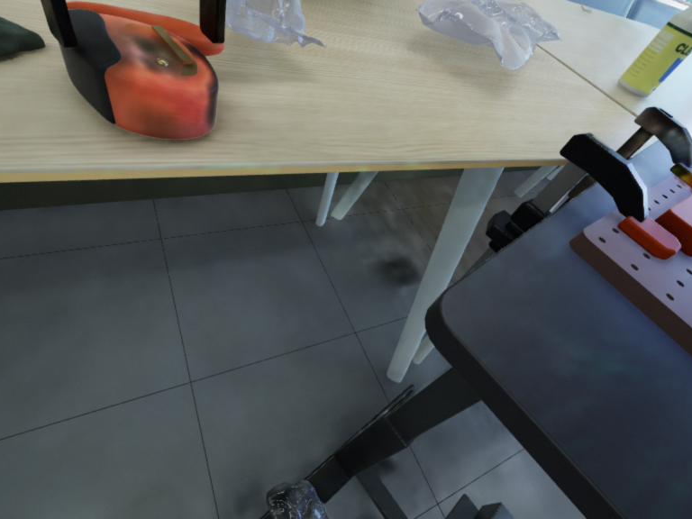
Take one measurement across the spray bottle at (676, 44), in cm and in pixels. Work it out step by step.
Real size ≈ 6.8 cm
Opposite edges: (660, 30), (688, 54)
Size in pixels = sqrt((688 - 660)^2 + (54 - 30)^2) = 37 px
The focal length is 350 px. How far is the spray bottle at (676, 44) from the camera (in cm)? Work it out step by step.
Distance = focal length * real size / size in pixels = 350 * 6.8 / 37 = 64.3 cm
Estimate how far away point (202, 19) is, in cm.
24.7
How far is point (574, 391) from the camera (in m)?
0.17
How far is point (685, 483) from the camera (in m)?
0.16
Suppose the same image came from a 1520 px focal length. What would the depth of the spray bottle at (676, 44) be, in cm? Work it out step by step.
Distance = focal length * real size / size in pixels = 1520 * 6.8 / 37 = 279.4 cm
